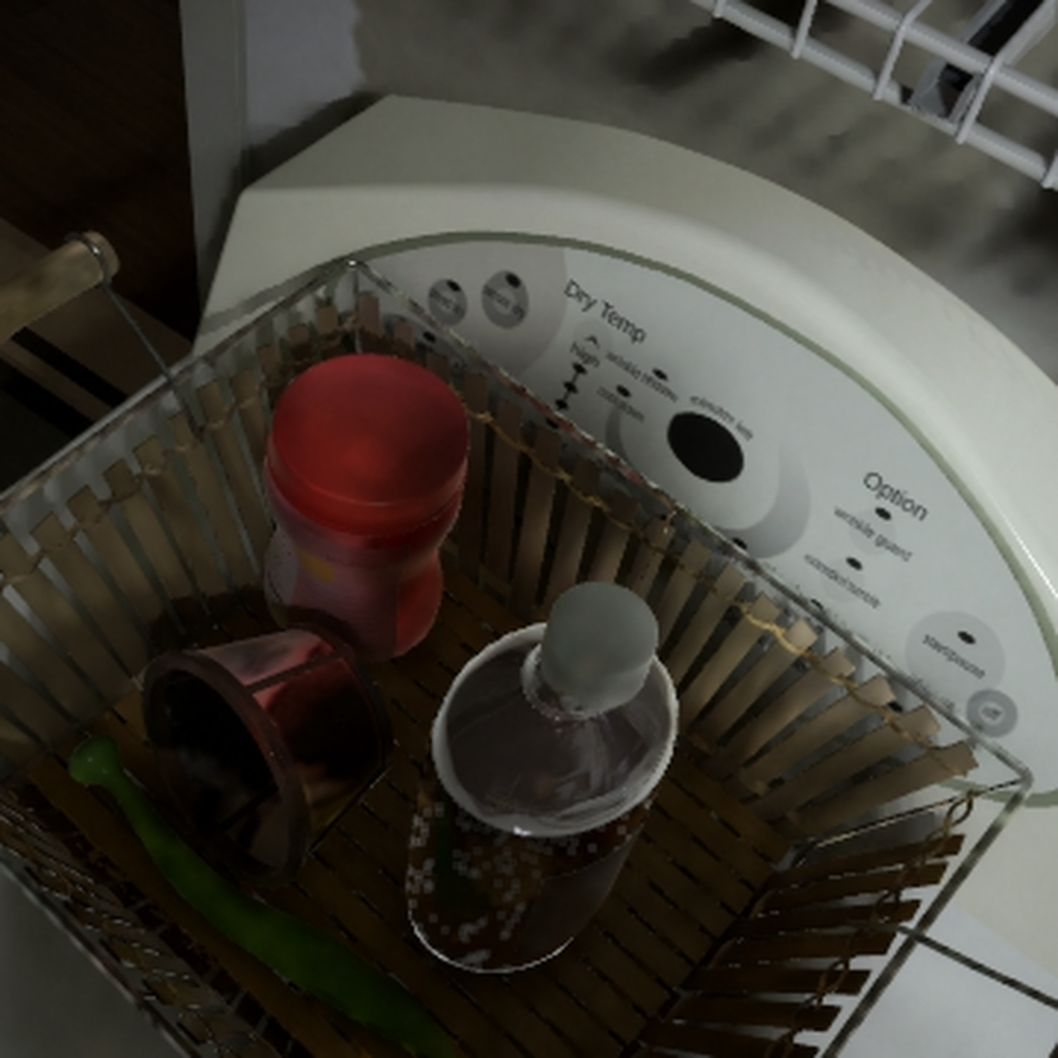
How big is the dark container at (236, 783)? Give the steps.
Actual size: about 7.3 cm
Edge pixels: (225, 643), (323, 838)
Size in pixels = sqrt((323 - 225)^2 + (838 - 643)^2) = 218 px
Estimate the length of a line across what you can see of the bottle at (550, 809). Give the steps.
Actual size: about 7.0 cm
Edge pixels: (420, 771), (637, 835)
Size in pixels = sqrt((637 - 420)^2 + (835 - 771)^2) = 226 px
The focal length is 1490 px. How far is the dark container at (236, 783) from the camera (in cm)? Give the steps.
Distance from the camera = focal length * actual size / size in pixels = 1490 * 7.3 / 218 = 49.9 cm
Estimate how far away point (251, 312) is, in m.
0.647
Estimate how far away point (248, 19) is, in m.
1.022
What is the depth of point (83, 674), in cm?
57.7
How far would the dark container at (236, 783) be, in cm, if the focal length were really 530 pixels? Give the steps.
Distance from the camera = focal length * actual size / size in pixels = 530 * 7.3 / 218 = 17.7 cm
